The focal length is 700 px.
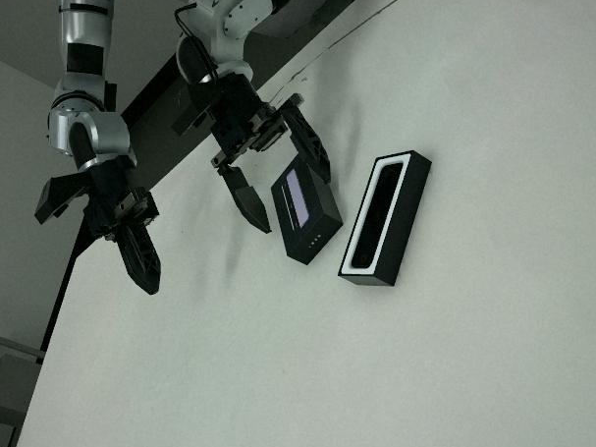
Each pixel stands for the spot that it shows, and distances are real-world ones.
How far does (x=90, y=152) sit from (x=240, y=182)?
0.154m

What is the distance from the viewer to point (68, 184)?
68.3 cm

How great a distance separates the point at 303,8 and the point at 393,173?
1.386 feet

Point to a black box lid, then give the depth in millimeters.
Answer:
[309, 223], 613 millimeters

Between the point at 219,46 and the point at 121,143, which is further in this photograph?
the point at 121,143

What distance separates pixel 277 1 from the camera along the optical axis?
0.672 m

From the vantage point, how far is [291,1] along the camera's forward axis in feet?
2.897

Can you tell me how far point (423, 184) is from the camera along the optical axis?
0.539 metres

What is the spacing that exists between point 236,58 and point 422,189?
0.829 ft

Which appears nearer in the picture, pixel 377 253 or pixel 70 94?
pixel 377 253

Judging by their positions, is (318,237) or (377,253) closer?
(377,253)

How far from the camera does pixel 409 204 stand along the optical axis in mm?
530

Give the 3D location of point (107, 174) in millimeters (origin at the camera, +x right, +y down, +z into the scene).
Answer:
(-191, -49, 707)

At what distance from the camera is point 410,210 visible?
0.531 meters

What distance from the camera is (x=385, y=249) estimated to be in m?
0.516

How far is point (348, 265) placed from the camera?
543mm

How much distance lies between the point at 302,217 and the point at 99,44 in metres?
0.431

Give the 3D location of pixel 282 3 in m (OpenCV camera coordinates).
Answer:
(-0.015, -0.212, 0.678)
